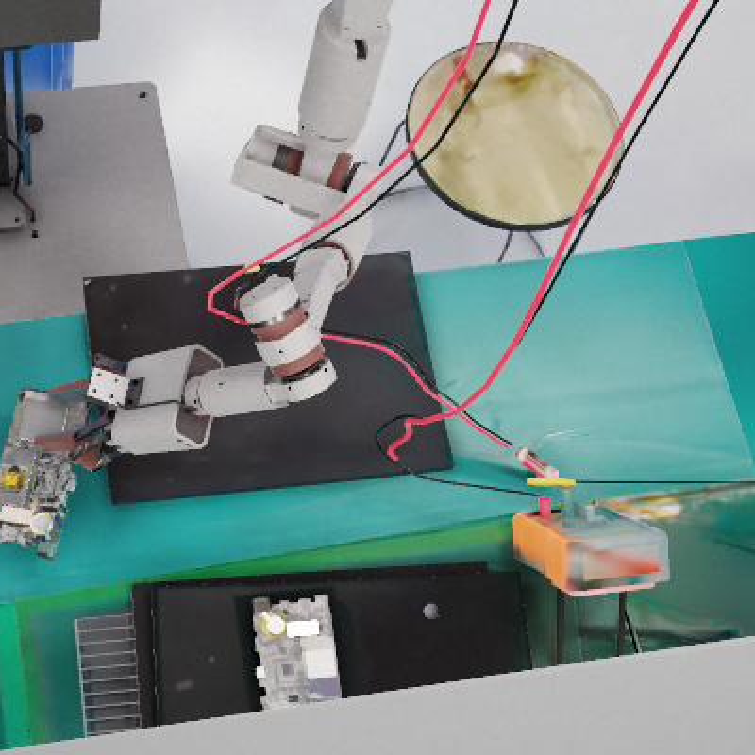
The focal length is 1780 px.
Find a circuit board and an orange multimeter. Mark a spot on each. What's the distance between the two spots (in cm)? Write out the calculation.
Circuit board: pixel (38, 518), depth ≈ 164.0 cm
Orange multimeter: pixel (559, 552), depth ≈ 157.4 cm
Gap in the image plane ≈ 47.0 cm
Depth gap = 164.0 − 157.4 = 6.6 cm
Distance = √(gap in the image plane² + depth gap²) = √(47.0² + 6.6²) = 47.5 cm
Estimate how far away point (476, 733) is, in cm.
42.8
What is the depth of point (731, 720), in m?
0.437
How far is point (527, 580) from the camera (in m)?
1.711
